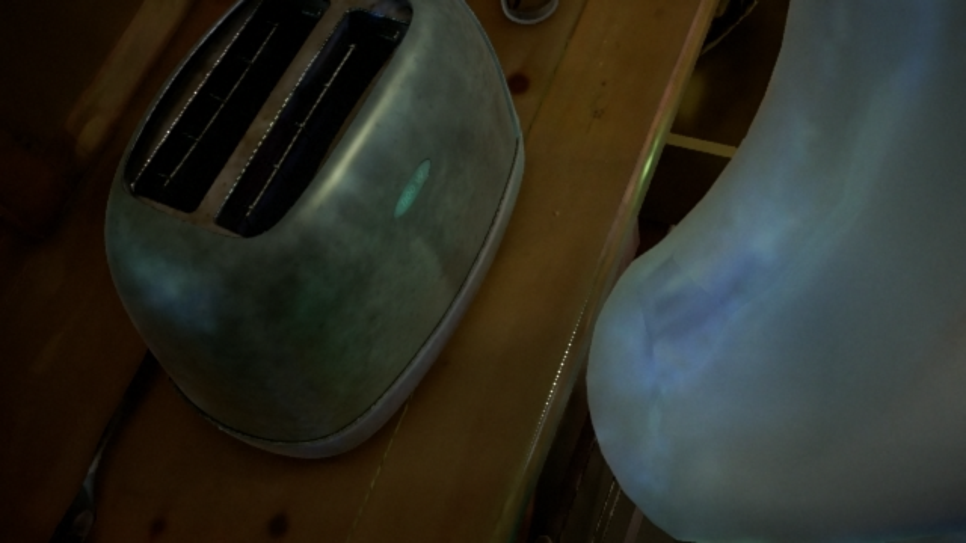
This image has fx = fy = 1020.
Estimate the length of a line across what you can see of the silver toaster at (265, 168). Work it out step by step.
True size ≈ 21.5 cm
Edge pixels: (152, 101), (475, 295)
Apparent size = √((475 - 152)² + (295 - 101)²) = 377 px
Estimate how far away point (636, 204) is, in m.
0.678
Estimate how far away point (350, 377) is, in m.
0.555
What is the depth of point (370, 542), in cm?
59.2
